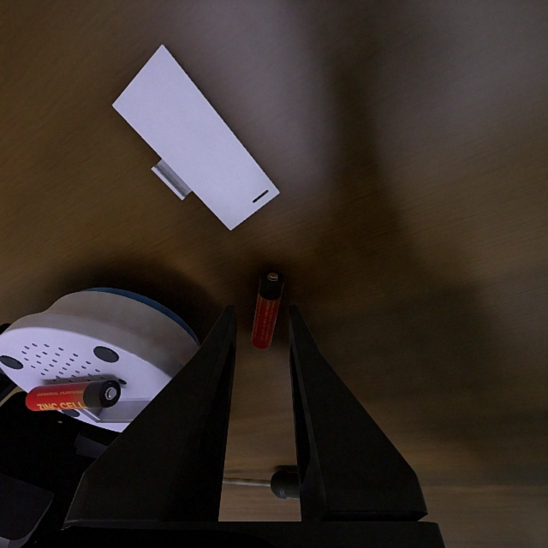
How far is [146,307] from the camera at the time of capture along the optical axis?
0.414ft

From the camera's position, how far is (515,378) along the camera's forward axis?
150 mm

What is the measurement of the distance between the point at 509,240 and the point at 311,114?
82 millimetres

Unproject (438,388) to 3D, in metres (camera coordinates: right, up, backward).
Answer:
(0.091, -0.063, -0.164)

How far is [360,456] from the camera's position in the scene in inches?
2.49

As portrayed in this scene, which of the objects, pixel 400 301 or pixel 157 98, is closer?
pixel 157 98

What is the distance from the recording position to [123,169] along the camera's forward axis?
0.357ft

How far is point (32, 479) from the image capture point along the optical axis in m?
0.163

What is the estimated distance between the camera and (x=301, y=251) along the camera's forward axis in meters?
0.120

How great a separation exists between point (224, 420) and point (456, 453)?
0.189 meters

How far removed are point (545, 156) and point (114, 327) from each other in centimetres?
15.0

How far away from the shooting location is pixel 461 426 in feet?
0.608

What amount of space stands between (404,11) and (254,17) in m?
0.037

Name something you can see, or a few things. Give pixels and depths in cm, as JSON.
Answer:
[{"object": "white battery cover", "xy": [213, 170], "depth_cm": 10.1}, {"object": "red battery", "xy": [261, 321], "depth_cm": 13.4}]

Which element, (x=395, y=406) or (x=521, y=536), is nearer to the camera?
(x=395, y=406)

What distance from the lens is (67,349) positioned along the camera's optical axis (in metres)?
0.111

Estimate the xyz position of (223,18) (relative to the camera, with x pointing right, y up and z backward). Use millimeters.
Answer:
(-13, 67, -78)

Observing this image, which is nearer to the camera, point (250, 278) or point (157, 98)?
point (157, 98)
